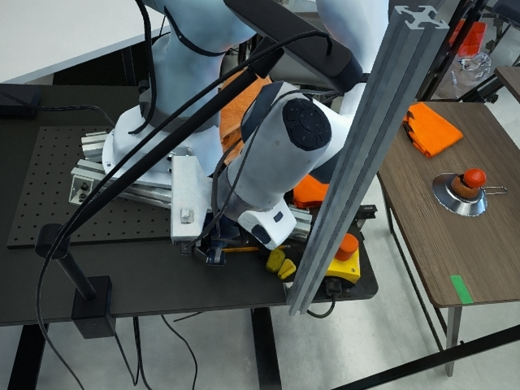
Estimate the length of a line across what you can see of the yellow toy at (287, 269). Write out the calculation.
True span ≈ 3.8 cm
Opposite edges: (283, 279), (291, 261)
Span in the image = √((291 - 283)² + (279 - 261)²) = 20 px
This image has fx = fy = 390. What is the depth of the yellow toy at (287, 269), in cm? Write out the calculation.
Distance from the camera = focal length · true span / span in the image = 390 · 3.8 / 20 = 74.1 cm
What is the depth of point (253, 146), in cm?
47.5
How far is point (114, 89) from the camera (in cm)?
97.6
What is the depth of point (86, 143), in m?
0.792
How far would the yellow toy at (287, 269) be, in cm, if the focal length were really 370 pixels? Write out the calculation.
Distance from the camera = focal length · true span / span in the image = 370 · 3.8 / 20 = 70.3 cm
